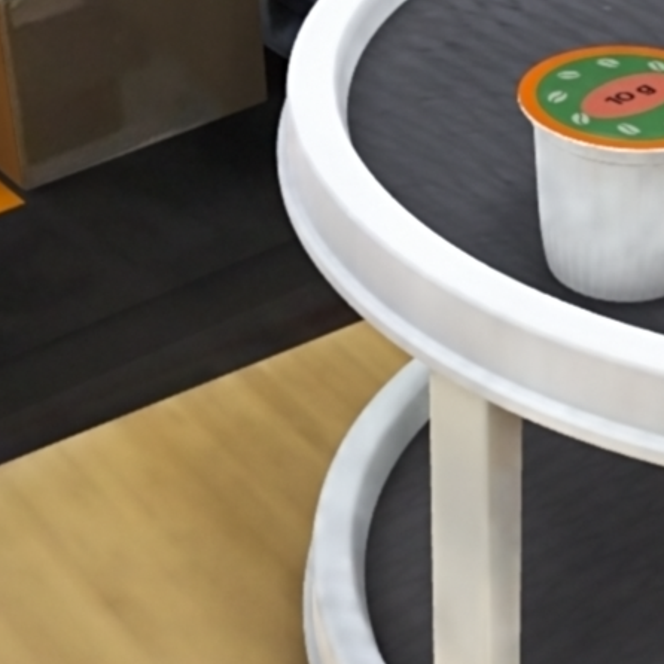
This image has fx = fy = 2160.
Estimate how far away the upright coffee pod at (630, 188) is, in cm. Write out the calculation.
True size ≈ 5.9 cm
Endpoints: (630, 47), (630, 302)
Size in the image = 302 − 47 = 255 px
Depth = focal length × true size / size in the image = 2160 × 5.9 / 255 = 50.0 cm
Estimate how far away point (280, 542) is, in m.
0.681
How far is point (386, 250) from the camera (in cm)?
48.7
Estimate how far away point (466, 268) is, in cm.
47.7
